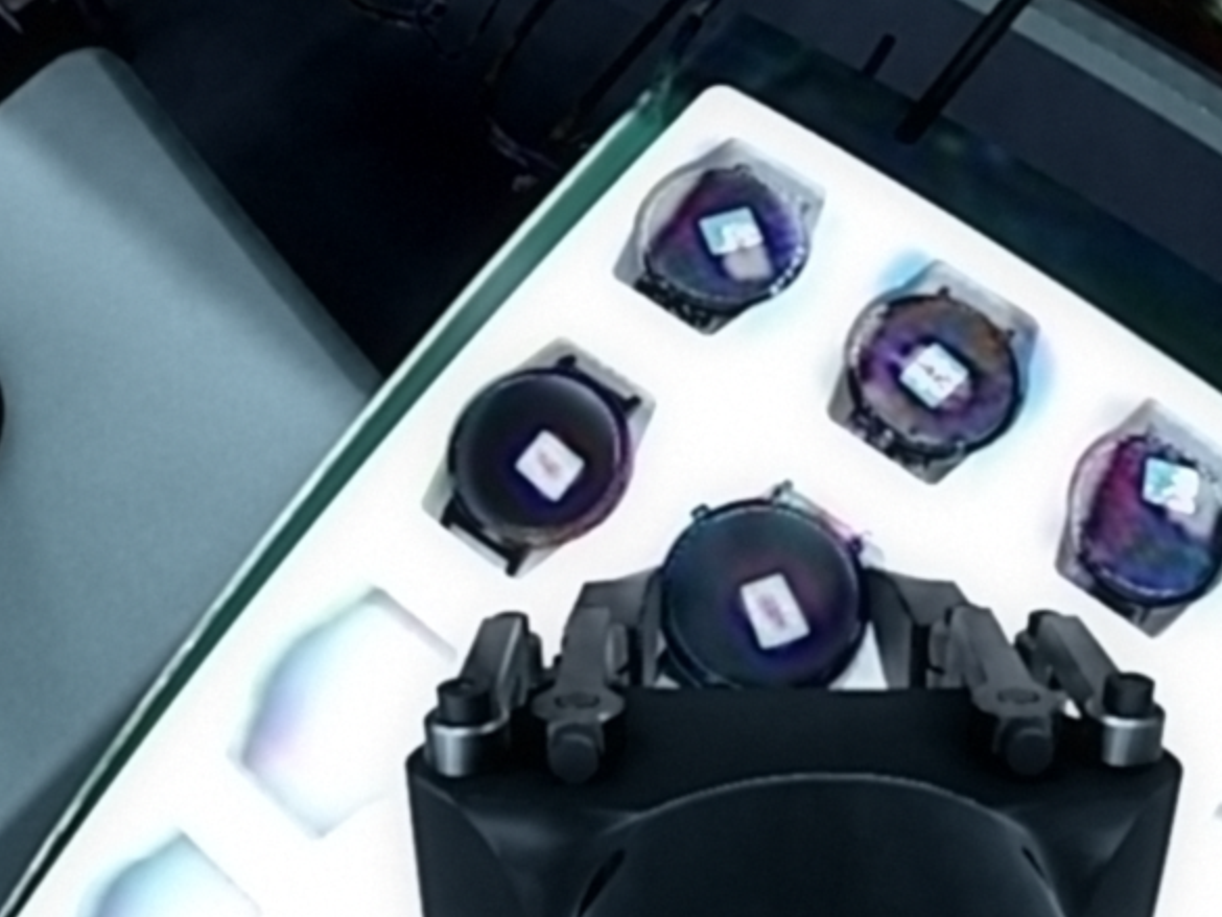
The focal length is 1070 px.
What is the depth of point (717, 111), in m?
0.290
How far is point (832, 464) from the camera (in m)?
0.253
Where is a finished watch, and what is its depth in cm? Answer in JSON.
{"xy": [909, 404], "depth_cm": 26.1}
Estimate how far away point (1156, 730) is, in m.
0.114
